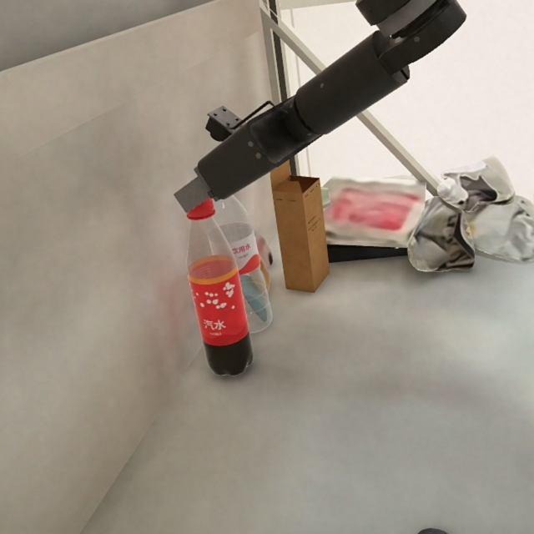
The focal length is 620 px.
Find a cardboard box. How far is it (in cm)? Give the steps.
Position in the image: (302, 222)
Endpoints: (294, 175), (307, 291)
Size in the image = √((307 - 294)² + (291 - 175)²) = 117 px
Real size ≈ 17.3 cm
Depth = focal length · real size / size in the image = 620 · 17.3 / 117 = 91.7 cm
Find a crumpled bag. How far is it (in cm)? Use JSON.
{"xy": [476, 178], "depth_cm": 103.4}
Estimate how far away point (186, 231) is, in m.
0.78
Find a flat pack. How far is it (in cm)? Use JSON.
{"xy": [367, 202], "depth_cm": 104.5}
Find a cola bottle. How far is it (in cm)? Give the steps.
Position in the image: (217, 263)
Endpoints: (192, 298), (241, 288)
Size in the image = √((241 - 192)² + (298 - 288)²) = 50 px
Real size ≈ 5.8 cm
Depth = focal length · real size / size in the image = 620 · 5.8 / 50 = 71.9 cm
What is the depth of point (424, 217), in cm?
98.3
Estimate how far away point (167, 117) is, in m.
0.73
